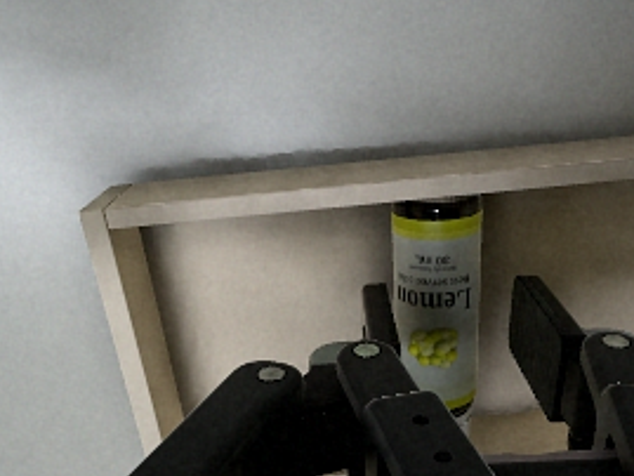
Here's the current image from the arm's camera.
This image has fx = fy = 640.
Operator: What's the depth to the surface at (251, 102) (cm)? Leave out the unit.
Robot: 17.7
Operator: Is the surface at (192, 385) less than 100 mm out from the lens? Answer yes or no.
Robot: No
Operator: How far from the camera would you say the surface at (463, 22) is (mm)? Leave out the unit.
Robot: 171
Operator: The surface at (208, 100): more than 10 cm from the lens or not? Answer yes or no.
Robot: Yes
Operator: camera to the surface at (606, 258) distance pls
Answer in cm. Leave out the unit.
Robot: 18.5
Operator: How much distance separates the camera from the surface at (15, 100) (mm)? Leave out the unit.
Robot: 177
